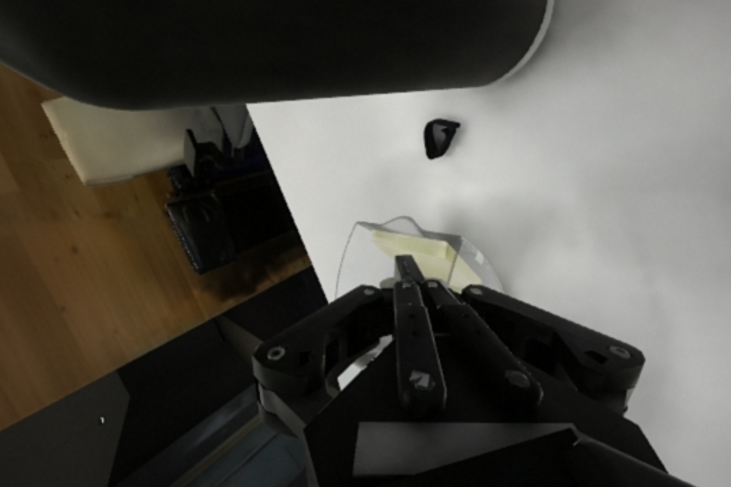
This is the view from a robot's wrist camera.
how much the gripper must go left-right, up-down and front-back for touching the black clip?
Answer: Move the gripper 0.046 metres right, 0.078 metres up and 0.079 metres forward.
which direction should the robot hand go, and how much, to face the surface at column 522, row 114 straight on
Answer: That's 0.088 metres right and 0.098 metres up.
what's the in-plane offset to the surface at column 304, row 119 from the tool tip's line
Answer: Needs 0.105 metres left and 0.115 metres up to point at the surface at column 304, row 119.
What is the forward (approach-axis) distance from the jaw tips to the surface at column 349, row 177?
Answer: 0.198 metres or so.
